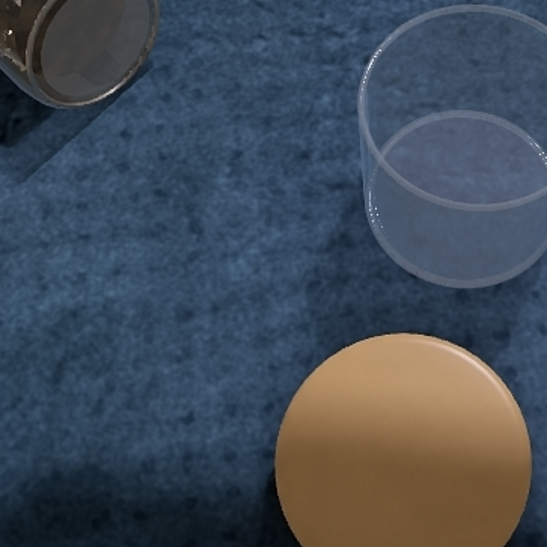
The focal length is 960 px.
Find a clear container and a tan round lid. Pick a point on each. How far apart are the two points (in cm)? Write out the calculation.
Clear container: pixel (443, 95), depth ≈ 17.8 cm
Tan round lid: pixel (345, 449), depth ≈ 14.4 cm
Offset in the image plane ≈ 5.9 cm
Depth offset = 17.8 - 14.4 = 3.4 cm
Total distance = √(offset in the image plane² + depth offset²) = √(5.9² + 3.4²) = 6.8 cm
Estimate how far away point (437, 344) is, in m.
0.151
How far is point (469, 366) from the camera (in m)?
0.150
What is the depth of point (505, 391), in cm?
14.8
